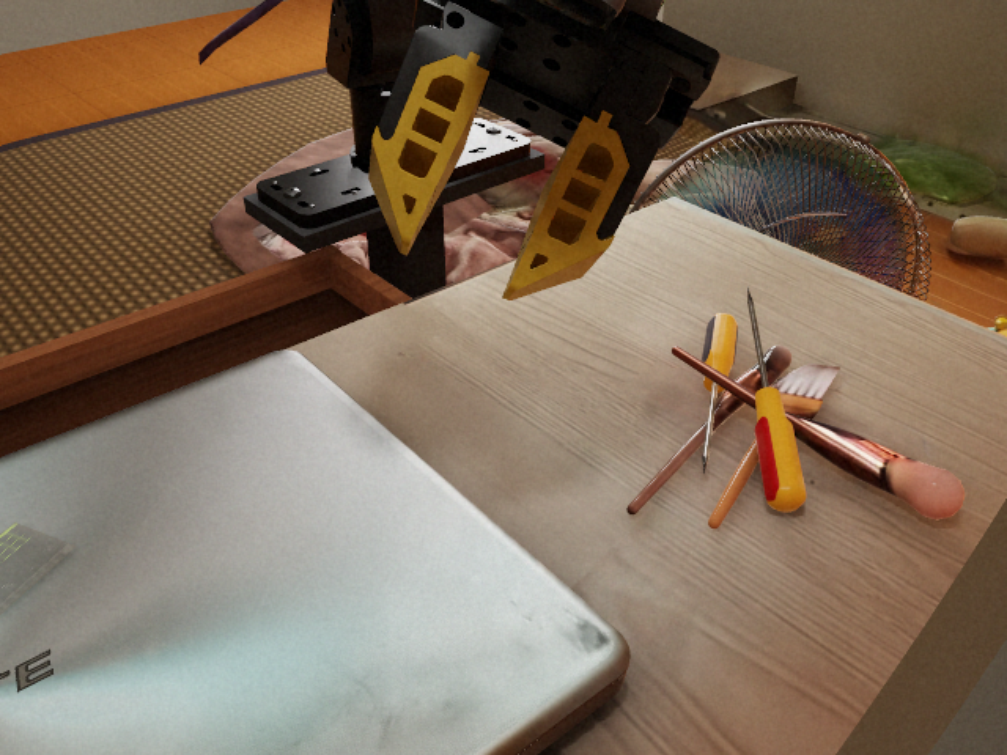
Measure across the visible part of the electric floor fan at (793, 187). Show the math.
Actual span ~ 28.6 cm
Opposite edges: (680, 154), (926, 227)
Span in pixels = sqrt((926 - 680)**2 + (227 - 154)**2) = 257 px
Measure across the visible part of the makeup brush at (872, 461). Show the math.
Actual span ~ 1.8 cm
Opposite edges: (864, 482), (879, 445)
Span in pixels = sqrt((879 - 864)**2 + (482 - 445)**2) = 40 px
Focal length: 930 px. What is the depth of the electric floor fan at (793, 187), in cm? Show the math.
Distance from the camera = focal length * actual span / span in pixels = 930 * 28.6 / 257 = 103.5 cm
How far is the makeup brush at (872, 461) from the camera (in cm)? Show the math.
Distance from the camera = focal length * actual span / span in pixels = 930 * 1.8 / 40 = 41.9 cm
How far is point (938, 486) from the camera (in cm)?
38.1
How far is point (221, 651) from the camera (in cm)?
30.9
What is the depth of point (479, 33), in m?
0.297
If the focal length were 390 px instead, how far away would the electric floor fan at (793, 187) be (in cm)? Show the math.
Distance from the camera = focal length * actual span / span in pixels = 390 * 28.6 / 257 = 43.4 cm
